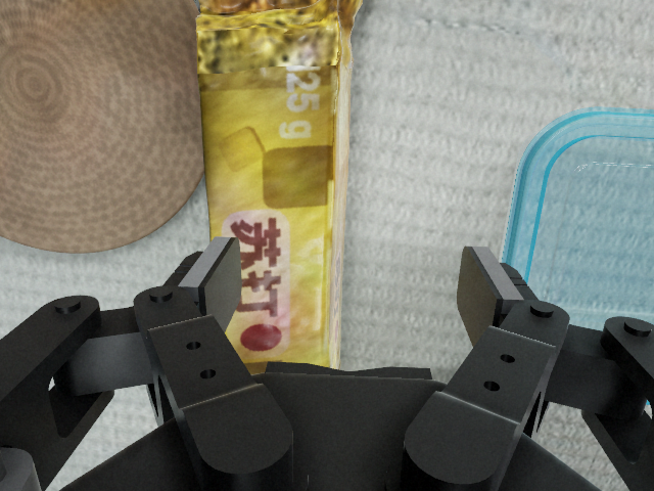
Answer this for the image: point column 446, row 158 closer to the camera than point column 328, row 447?
Answer:
No.
Please report the distance between the lens and point column 178, row 311. Round it.
Answer:
I'd estimate 11cm.
For this image, determine the depth of point column 461, row 432. Round it.
Answer:
Its depth is about 6cm.
Would you say point column 425, row 26 or point column 209, row 396 is farther from the camera?
Answer:
Point column 425, row 26 is more distant.
how far is point column 446, row 158 from point column 209, row 396 in real life
Round it.
Answer:
Best guess: 18cm.
What's the depth to point column 285, row 98? Round it.
Answer:
About 18cm from the camera.
